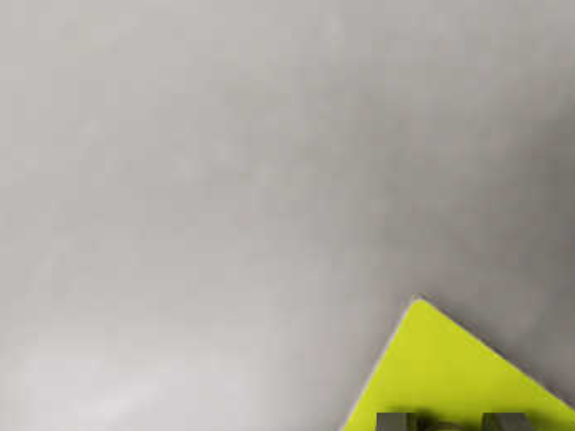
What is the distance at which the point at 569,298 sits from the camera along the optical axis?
111 mm

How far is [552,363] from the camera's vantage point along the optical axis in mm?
115

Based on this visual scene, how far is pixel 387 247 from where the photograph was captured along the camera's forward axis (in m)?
0.113

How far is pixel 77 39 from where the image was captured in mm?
112

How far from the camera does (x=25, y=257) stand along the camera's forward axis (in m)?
0.122

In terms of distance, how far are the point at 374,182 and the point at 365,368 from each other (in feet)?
0.110

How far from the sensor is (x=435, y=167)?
0.358 feet

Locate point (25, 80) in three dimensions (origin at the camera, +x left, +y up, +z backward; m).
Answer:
(0.039, 0.020, -0.115)

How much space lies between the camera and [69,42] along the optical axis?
0.112 meters

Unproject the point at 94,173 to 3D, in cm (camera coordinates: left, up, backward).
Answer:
(3.0, 0.6, -11.7)

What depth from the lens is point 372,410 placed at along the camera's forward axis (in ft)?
0.385

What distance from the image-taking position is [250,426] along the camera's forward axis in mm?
125

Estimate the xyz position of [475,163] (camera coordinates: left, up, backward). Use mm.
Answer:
(-30, 8, -108)
